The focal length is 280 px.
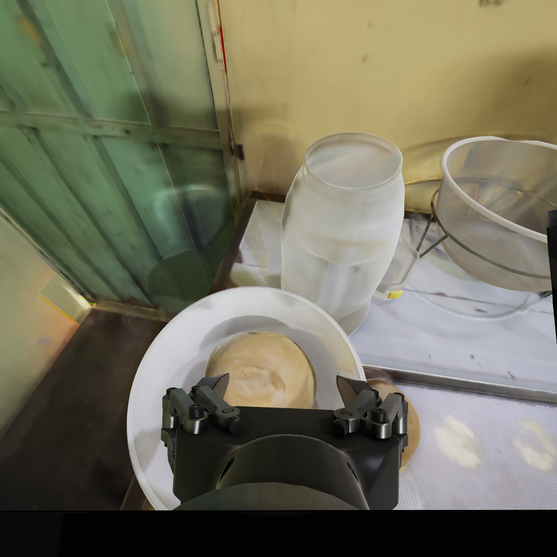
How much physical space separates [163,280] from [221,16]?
103.4cm

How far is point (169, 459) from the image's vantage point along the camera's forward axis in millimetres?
141

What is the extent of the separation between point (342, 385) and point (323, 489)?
142 millimetres

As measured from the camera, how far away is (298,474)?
0.071 m

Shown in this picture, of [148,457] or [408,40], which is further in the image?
[408,40]

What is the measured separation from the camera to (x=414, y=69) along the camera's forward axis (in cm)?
47.2

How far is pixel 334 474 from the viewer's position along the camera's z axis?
0.076 m

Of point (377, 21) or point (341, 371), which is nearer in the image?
point (341, 371)

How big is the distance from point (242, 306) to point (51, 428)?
1486 mm

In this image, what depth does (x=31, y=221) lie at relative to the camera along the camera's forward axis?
3.602ft

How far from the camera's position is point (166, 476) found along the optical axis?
0.795 feet

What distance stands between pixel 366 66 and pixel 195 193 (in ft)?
1.793

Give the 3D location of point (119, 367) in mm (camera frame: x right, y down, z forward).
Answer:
(-812, 452, 1412)

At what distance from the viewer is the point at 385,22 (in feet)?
1.421

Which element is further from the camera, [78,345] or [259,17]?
[78,345]

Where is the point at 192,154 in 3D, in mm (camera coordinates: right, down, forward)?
(-225, -325, 727)

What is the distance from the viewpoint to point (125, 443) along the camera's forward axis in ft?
3.988
